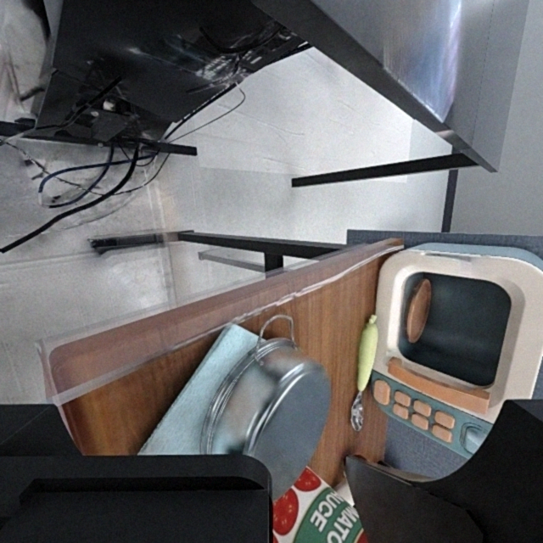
### Lateral offset direction of the spot at pixel (240, 372) relative to the TCP: left or right?
Left

### which direction should the robot hand go, and how much, to face the light blue folded cloth at (221, 361) straight on
Left by 1.2 inches / up by 1.8 inches

### Left/right offset of the silver metal pot at (280, 433) with respect to the end effector?
Right by 0.1 inches

### After going 2 inches forward, am I still short of the light blue folded cloth at (221, 361)?
Nope

